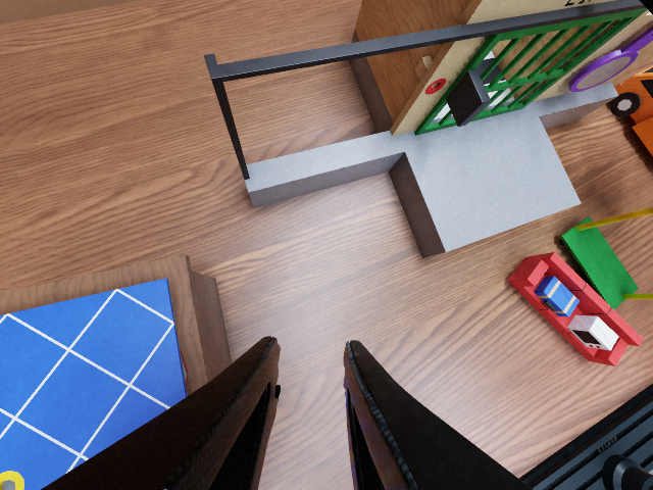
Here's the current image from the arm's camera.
<question>For the fingers to point straight at the surface at [29, 184], how much horizontal and vertical travel is needed (millimetres)?</question>
<answer>322mm to the left, then 27mm up</answer>
<question>Give me the in-plane correction for aiming the gripper at the surface at [108, 435]. Give it in millimetres.</question>
<answer>128mm to the left, then 98mm down</answer>
<question>How far is the long red toy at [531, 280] laterally from where the fingertips are (millimetres)?</question>
<answer>251mm to the right</answer>
<question>How far forward along the tool axis does the surface at [29, 184] sit relative to the gripper's fingertips (millimetres)?</question>
<answer>230mm</answer>
<question>Sideways adjustment for the surface at [429, 289] (millimetres)?</question>
<answer>135mm to the right</answer>
